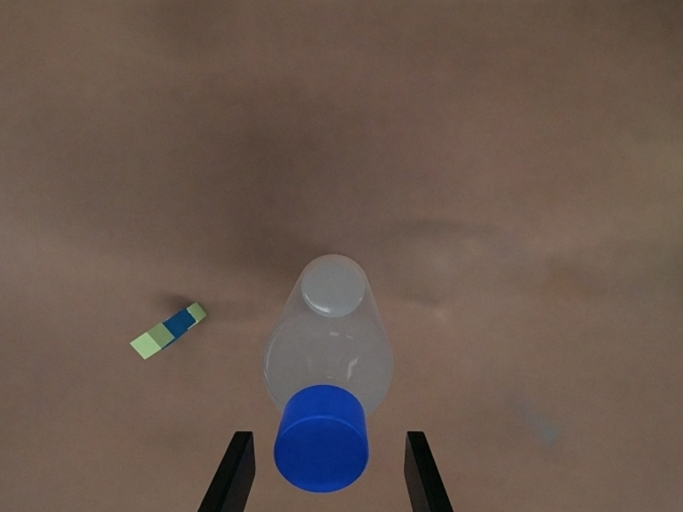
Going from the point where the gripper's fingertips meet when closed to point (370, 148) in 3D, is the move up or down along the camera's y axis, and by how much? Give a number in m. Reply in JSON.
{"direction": "up", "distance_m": 0.191}

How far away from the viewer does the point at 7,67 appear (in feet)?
0.832

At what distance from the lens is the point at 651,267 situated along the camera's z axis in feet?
0.985

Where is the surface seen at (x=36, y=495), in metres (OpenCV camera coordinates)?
(-0.427, 0.335, 0.364)

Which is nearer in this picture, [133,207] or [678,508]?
[133,207]

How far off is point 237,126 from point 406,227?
8.10 inches

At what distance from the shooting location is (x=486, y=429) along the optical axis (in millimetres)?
346

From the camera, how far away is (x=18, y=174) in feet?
0.900

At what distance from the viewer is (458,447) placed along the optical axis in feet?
1.154

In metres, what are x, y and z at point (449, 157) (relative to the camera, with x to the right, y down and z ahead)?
(0.114, -0.103, 0.274)

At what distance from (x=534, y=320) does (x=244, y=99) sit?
0.408m

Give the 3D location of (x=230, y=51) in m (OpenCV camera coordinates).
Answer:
(-0.107, -0.198, 0.252)

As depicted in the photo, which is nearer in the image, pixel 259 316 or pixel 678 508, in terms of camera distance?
pixel 259 316

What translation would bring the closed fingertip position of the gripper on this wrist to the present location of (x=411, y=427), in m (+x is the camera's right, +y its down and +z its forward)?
(0.097, 0.147, 0.233)

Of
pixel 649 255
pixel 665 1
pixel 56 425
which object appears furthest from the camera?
pixel 56 425

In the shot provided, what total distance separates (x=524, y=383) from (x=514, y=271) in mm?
152

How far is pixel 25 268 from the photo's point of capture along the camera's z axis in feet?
0.970

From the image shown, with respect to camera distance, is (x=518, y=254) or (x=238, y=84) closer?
(x=238, y=84)

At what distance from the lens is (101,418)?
0.338 meters

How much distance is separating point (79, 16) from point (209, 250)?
245mm

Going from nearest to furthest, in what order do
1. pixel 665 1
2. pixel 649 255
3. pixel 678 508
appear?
pixel 665 1, pixel 649 255, pixel 678 508

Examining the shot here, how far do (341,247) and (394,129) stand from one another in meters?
0.135

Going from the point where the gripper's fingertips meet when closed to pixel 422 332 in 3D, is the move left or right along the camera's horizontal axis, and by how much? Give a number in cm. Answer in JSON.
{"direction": "right", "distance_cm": 10.3}

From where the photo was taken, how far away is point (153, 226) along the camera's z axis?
28.7cm

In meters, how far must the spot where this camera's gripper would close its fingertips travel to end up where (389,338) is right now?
0.216

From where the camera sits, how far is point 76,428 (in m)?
0.341

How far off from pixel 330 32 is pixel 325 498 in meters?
0.570
